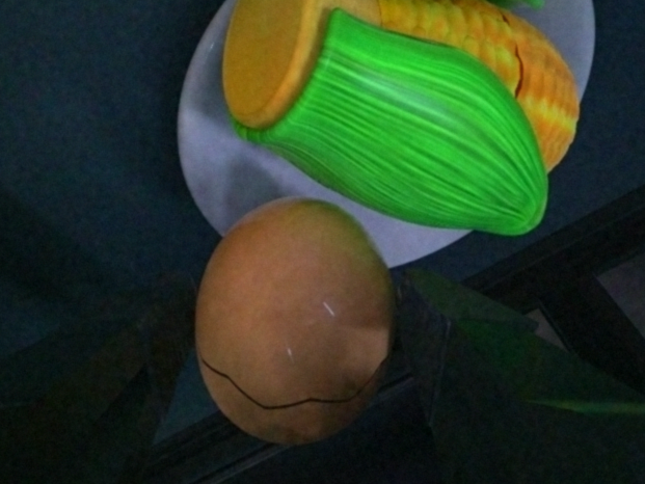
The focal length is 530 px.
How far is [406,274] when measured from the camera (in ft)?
0.354

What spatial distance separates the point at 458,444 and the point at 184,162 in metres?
0.077

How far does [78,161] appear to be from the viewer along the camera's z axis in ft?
0.389

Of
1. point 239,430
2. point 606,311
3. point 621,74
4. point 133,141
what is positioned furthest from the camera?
point 239,430

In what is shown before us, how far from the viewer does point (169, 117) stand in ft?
0.383

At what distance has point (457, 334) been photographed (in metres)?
0.083

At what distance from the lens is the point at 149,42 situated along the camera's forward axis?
104 millimetres

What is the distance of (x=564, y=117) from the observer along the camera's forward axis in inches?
3.90

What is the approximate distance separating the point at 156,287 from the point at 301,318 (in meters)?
0.035

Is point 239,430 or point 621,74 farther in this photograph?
point 239,430

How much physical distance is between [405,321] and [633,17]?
0.097 meters

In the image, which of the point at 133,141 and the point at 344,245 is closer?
the point at 344,245

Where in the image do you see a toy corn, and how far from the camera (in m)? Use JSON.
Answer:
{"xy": [367, 114], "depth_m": 0.076}

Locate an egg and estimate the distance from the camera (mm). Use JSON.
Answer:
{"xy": [288, 328], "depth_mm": 88}

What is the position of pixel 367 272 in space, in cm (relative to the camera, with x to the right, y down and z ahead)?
(0.8, 0.5, 9.2)

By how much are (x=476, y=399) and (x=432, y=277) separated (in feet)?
0.110

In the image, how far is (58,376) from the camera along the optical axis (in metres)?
0.069

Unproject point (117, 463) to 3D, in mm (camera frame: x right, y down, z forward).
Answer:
(-33, 36, 86)

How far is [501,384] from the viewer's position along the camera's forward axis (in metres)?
0.067
